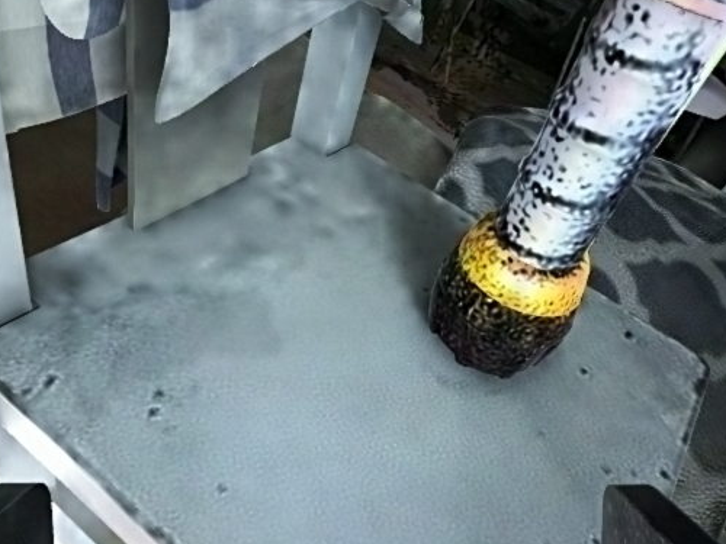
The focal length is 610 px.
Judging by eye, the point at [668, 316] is 47cm from the camera.
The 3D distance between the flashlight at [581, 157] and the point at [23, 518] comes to 21cm.
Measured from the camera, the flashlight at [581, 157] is 23cm away.
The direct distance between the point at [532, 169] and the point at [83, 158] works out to 154cm.
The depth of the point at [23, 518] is 8cm.
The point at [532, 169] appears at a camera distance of 25cm.
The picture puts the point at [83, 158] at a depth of 155cm.
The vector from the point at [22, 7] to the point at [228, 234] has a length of 14cm.
